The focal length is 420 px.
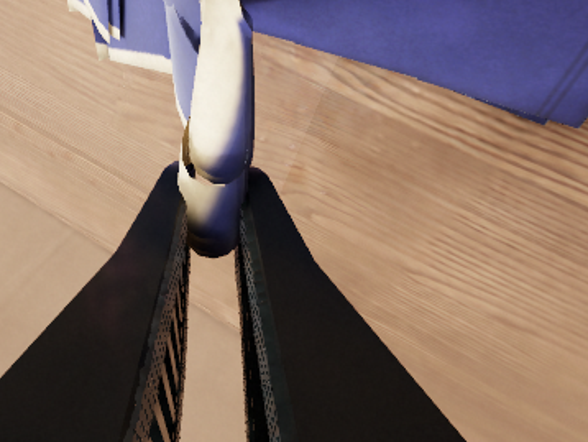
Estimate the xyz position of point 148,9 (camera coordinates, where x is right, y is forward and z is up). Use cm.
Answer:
(-5.7, 14.1, 8.2)

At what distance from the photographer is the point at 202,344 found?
0.530 meters

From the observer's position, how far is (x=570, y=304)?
1.077 ft

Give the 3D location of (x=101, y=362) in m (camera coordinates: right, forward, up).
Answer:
(-0.021, 0.046, -0.014)

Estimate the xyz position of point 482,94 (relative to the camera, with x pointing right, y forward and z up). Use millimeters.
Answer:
(91, 227, 68)

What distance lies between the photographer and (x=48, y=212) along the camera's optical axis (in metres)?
0.538

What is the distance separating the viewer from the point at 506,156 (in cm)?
26.0

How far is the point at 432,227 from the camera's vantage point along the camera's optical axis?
31.9 cm

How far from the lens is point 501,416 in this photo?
17.95 inches

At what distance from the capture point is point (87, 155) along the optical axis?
40.8cm

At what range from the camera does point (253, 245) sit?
0.066 meters

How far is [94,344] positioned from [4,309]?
530 millimetres

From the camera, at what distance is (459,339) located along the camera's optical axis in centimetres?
39.9
